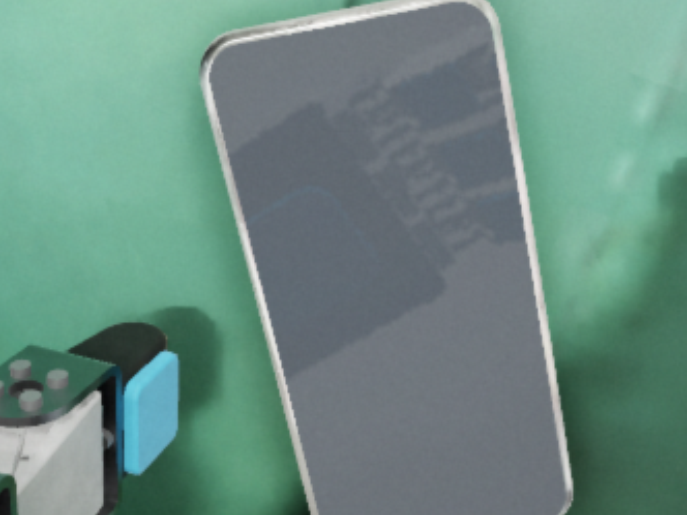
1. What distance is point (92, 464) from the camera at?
19.1 centimetres
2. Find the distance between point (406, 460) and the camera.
28.0 centimetres
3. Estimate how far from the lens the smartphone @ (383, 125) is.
24.4 centimetres
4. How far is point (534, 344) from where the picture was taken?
26.9 centimetres
